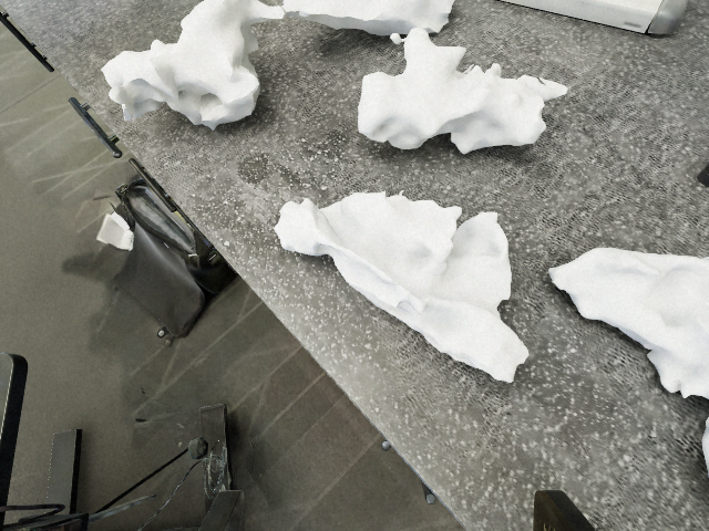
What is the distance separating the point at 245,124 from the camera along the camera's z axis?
37.7 centimetres

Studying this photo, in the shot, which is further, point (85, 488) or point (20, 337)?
point (20, 337)

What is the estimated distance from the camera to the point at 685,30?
364 millimetres

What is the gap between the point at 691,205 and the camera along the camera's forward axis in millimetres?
294

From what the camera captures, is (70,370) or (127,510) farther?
(70,370)

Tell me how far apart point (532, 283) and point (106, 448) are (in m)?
1.273

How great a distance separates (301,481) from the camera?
1014 mm

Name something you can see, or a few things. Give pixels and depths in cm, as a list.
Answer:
- white crumpled paper (393,251): 26.5 cm

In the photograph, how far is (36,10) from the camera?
1.625ft

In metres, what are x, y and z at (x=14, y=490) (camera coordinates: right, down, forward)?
(-0.952, 0.632, 1.079)

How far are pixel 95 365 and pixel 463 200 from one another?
1.318 metres

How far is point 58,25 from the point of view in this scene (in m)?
0.476

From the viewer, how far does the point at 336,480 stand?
3.303 feet

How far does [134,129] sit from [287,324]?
0.270 meters

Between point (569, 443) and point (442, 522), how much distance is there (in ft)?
2.905

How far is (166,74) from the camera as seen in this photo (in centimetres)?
30.2

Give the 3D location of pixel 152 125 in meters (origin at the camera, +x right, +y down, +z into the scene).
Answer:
(-0.205, -0.142, 0.390)

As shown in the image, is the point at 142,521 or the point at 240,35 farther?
the point at 142,521
